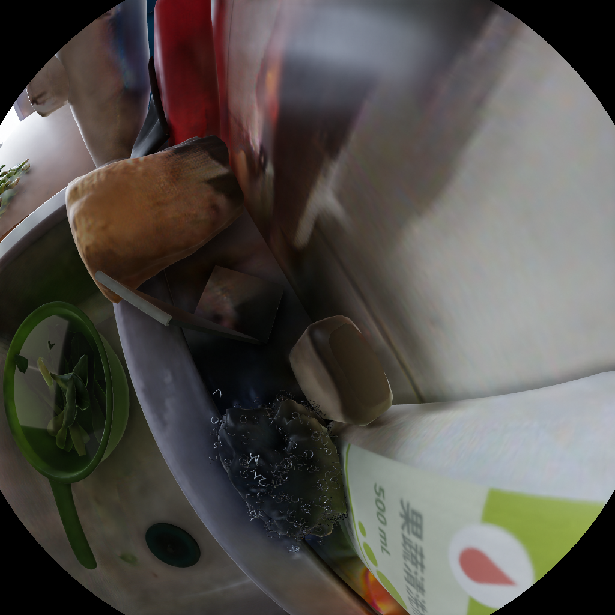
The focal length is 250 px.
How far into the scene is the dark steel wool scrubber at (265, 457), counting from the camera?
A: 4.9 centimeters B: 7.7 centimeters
B: 7.7 centimeters
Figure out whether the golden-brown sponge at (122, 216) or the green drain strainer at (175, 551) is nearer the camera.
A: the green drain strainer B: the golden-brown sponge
B: the golden-brown sponge
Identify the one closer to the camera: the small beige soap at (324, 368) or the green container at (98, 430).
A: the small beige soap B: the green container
A: the small beige soap
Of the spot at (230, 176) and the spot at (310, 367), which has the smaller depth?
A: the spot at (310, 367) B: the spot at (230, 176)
A: the spot at (310, 367)
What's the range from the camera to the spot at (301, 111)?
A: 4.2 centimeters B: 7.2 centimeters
B: 7.2 centimeters
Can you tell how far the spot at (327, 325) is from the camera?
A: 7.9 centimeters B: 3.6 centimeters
A: 7.9 centimeters
